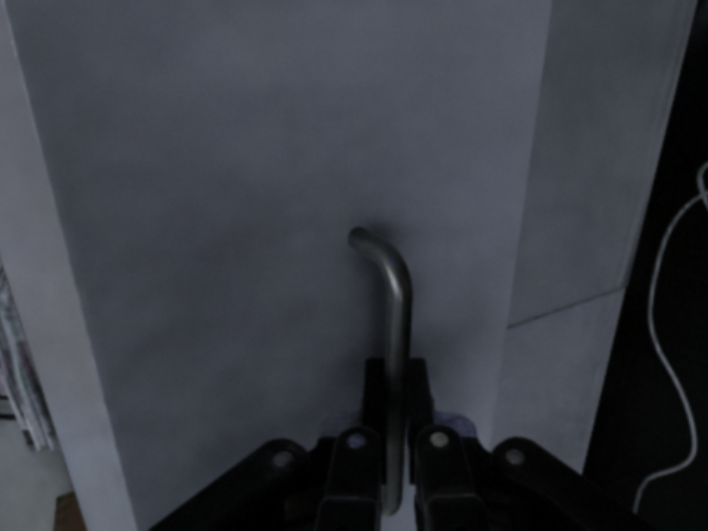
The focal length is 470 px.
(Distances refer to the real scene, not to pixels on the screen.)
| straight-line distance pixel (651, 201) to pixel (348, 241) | 31.2 inches. |
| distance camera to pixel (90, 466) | 14.8 inches. |
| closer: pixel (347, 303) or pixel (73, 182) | Pixel (73, 182). |
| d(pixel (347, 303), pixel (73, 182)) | 3.4 inches. |
